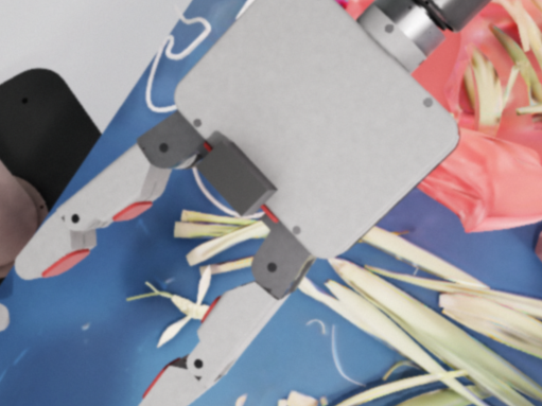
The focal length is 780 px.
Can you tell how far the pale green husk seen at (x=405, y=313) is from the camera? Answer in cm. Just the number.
75.0

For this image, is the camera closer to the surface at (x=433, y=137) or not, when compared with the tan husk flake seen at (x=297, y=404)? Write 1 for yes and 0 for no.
1

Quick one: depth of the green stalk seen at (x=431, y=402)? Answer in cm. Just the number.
71.8

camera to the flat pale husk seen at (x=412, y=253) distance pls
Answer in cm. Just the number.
78.0

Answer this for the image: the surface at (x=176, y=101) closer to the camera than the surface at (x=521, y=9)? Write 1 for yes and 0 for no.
1

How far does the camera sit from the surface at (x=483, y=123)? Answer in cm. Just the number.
81.5

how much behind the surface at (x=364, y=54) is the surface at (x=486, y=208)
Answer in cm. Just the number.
22.7

